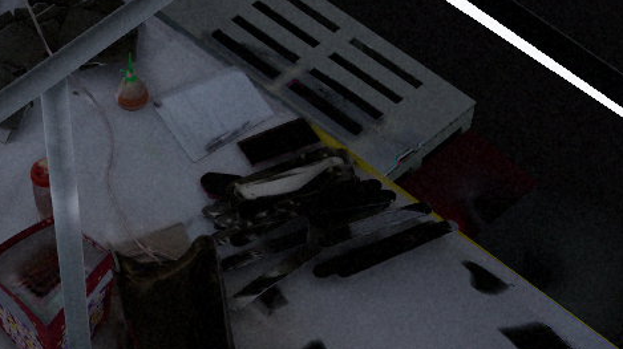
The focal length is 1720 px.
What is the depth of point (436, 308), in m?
3.486
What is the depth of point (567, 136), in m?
4.752
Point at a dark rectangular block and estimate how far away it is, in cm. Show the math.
Location: (266, 143)
Edges: (243, 155), (313, 130)
Apparent size = sqrt((313 - 243)**2 + (155 - 130)**2) = 74 px
Actual size ~ 16.9 cm
Distance = focal length * actual size / apparent size = 1720 * 16.9 / 74 = 392.8 cm
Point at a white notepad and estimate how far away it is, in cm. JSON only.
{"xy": [185, 105], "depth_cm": 383.3}
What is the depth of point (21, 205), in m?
3.661
